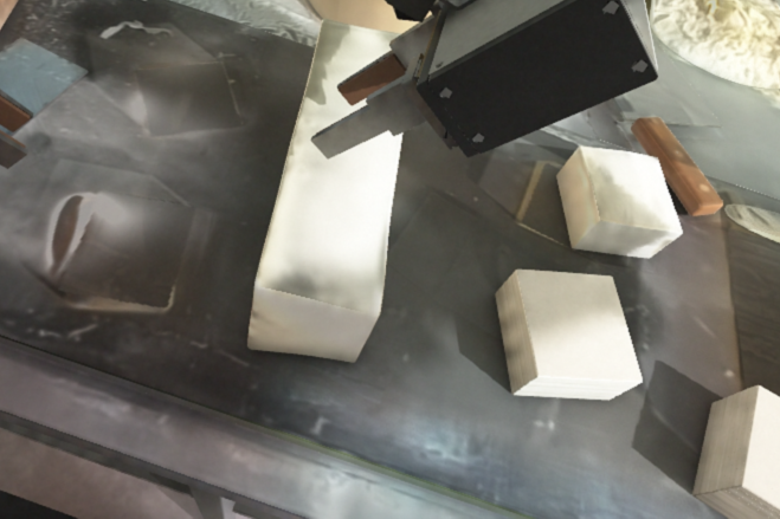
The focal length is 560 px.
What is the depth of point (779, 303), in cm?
48.3
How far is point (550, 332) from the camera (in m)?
0.383
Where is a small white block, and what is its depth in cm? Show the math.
Pixel: (624, 185)
Opposite edges: (613, 253), (625, 151)
Size in the image = √((625 - 613)² + (253 - 151)²) = 103 px
Real size ≈ 9.0 cm
Distance from the camera = focal length × real size / size in the image = 560 × 9.0 / 103 = 48.9 cm
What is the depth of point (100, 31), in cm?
52.7
